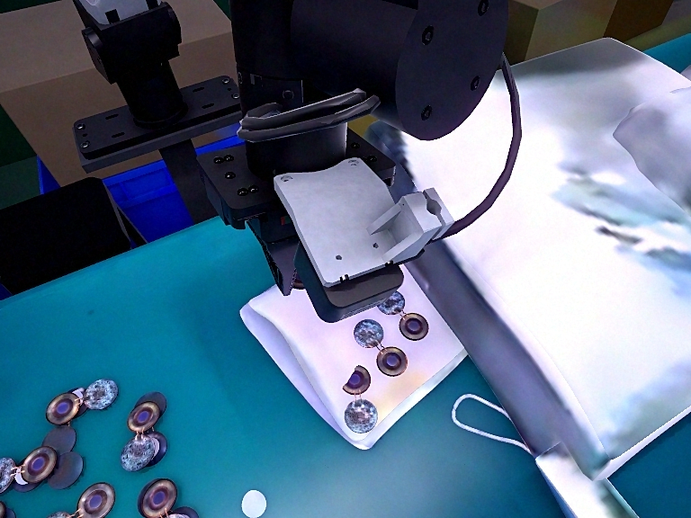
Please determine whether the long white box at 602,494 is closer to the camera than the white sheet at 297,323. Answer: yes
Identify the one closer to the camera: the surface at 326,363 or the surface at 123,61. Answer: the surface at 326,363
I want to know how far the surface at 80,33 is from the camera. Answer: approximately 1.072 m
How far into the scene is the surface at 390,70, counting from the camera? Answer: approximately 0.137 m
